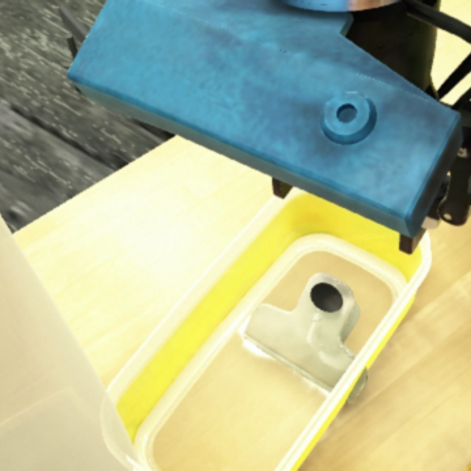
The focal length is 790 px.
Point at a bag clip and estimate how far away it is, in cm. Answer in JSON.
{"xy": [288, 342], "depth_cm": 52.6}
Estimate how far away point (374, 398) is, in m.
0.525
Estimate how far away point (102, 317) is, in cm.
57.6
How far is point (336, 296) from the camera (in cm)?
51.5
